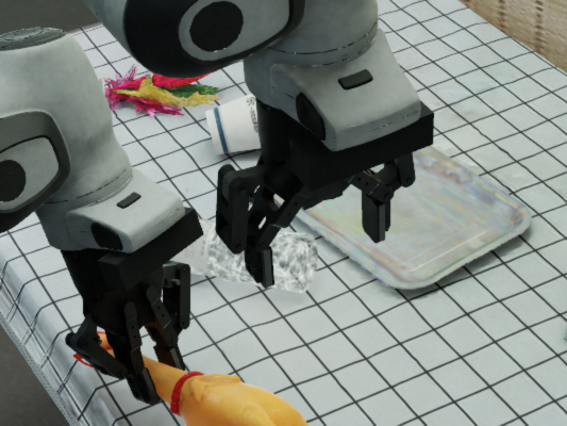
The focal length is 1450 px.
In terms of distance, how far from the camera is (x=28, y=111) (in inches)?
44.22

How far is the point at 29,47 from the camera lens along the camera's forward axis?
112.5cm

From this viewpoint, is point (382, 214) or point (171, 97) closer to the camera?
point (382, 214)

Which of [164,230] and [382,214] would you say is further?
[164,230]

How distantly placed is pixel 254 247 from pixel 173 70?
19.8cm

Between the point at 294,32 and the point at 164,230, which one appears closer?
the point at 294,32

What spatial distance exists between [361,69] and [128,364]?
0.463m

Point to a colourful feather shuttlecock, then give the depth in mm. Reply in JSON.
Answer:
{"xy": [164, 100], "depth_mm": 1745}

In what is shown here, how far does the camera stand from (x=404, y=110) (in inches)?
34.93

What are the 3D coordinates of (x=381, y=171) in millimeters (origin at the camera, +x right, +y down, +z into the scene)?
(70, -29, 1045)

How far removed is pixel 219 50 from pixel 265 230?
196 millimetres

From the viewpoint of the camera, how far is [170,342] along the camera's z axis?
4.223ft

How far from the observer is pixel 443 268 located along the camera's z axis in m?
1.466

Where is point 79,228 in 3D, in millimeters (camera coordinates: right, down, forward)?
(-165, 12, 1176)

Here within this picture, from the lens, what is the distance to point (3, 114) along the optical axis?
1114 mm

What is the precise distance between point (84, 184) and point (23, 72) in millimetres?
105

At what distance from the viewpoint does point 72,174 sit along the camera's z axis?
1162mm

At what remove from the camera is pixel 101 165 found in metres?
1.174
